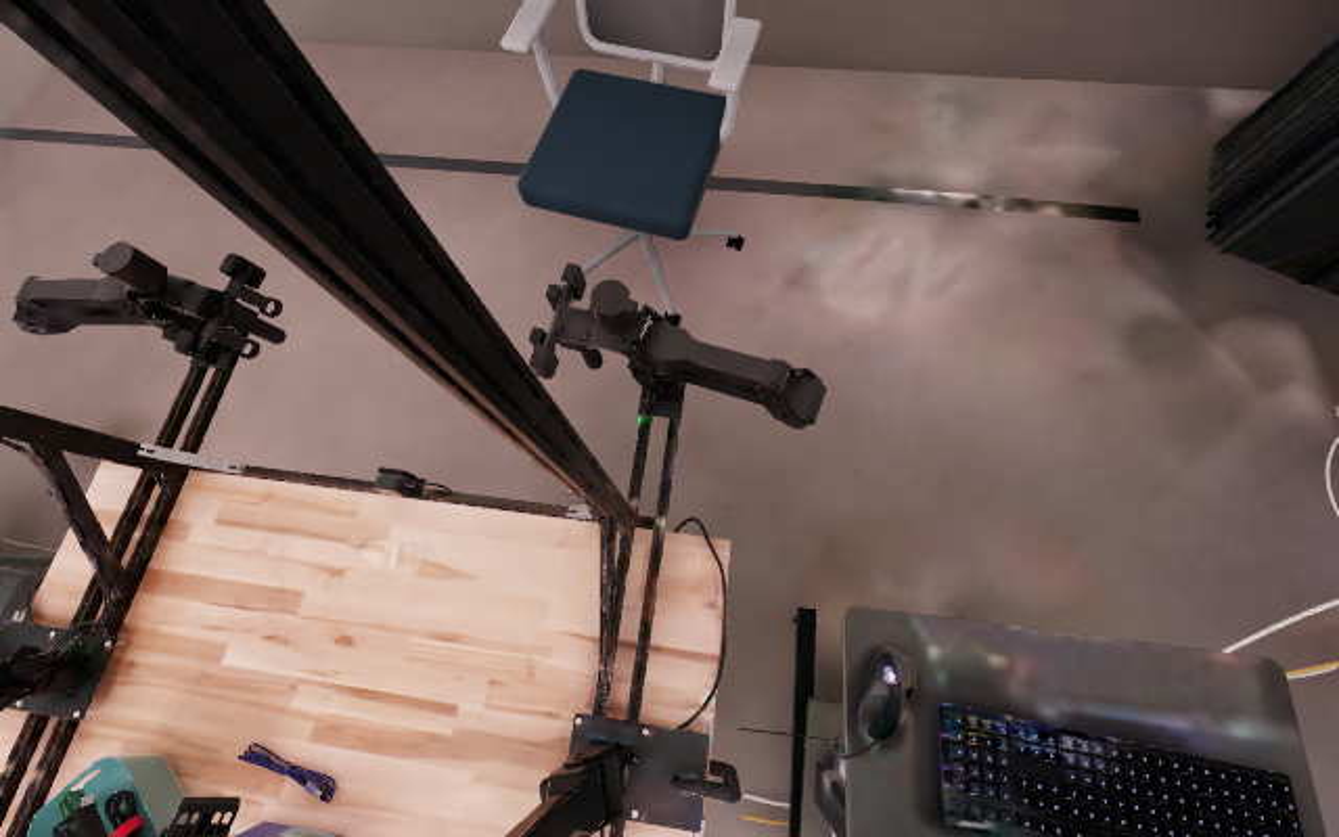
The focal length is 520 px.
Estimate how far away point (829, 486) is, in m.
1.748
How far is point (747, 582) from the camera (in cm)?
165.9
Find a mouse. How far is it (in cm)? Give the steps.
Pixel: (892, 670)
Edge pixels: (872, 738), (900, 653)
Size in the image = √((900 - 872)² + (738 - 653)²) = 89 px
Physical size ≈ 12.1 cm
Depth = focal length · physical size / size in the image = 520 · 12.1 / 89 = 70.7 cm
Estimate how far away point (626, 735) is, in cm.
79.4
